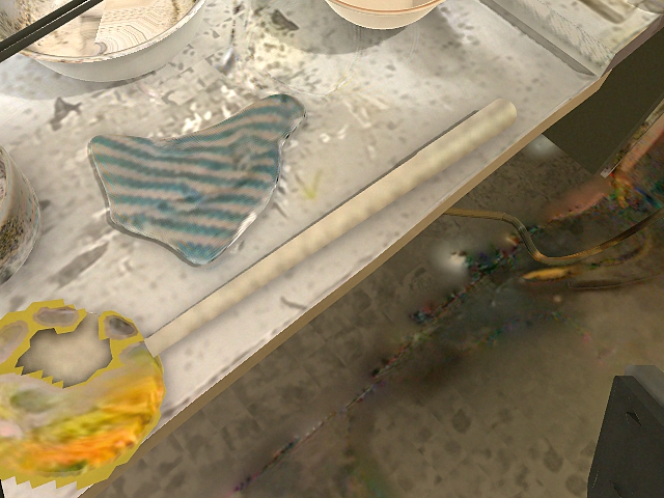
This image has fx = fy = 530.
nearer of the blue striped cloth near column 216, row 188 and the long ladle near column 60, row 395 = long ladle
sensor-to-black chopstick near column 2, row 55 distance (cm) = 43
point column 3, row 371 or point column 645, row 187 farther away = point column 645, row 187
